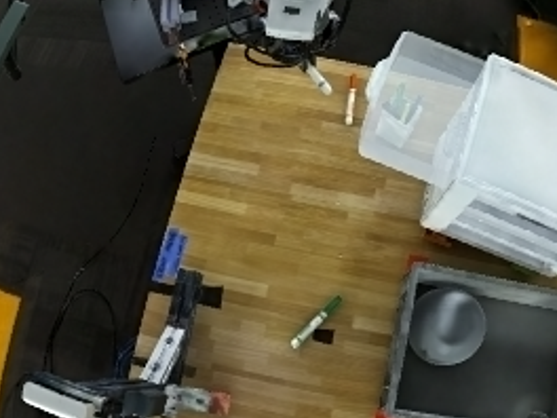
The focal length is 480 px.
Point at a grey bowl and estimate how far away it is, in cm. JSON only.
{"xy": [454, 340], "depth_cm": 83.6}
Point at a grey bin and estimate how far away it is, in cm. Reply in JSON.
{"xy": [534, 330], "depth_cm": 94.1}
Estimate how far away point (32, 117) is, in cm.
190.6
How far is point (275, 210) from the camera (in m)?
1.013
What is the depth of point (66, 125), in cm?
189.5
